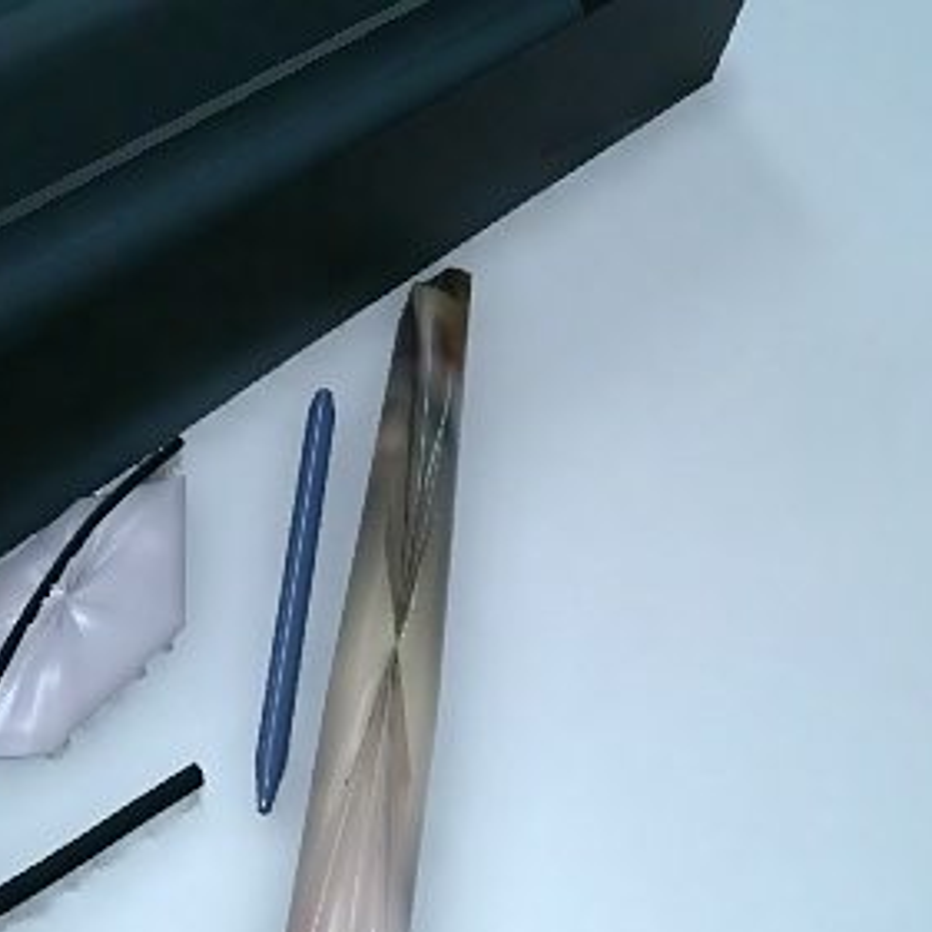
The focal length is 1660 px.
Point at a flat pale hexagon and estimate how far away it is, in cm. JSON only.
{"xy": [87, 605], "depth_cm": 27.1}
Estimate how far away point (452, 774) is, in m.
0.271
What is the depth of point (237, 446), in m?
0.303
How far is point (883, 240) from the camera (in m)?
0.358
